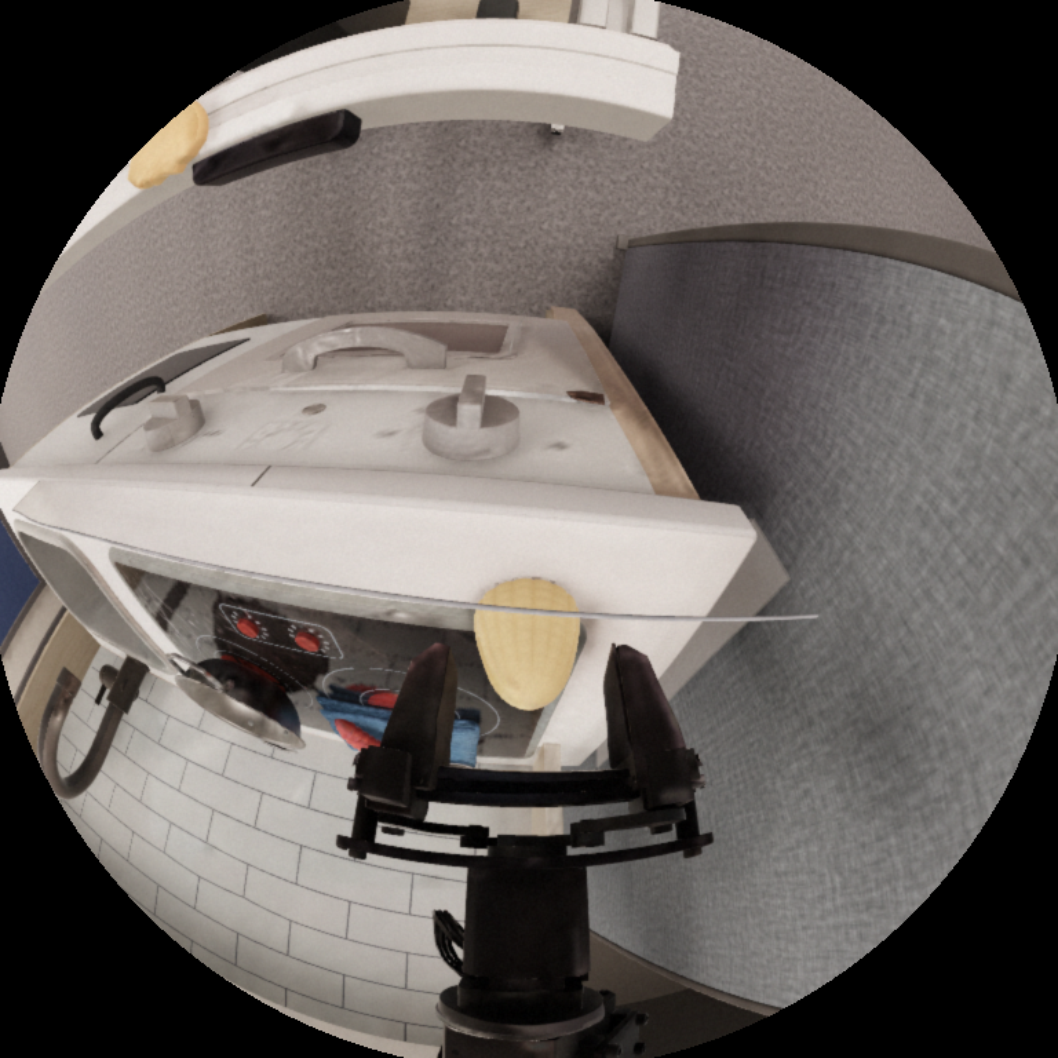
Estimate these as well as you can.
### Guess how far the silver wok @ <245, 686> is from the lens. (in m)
about 0.153 m

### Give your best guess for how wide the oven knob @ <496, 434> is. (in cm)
about 3.7 cm

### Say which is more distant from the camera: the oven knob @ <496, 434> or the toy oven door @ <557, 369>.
the toy oven door

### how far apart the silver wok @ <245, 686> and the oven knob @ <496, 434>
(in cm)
about 19.1 cm

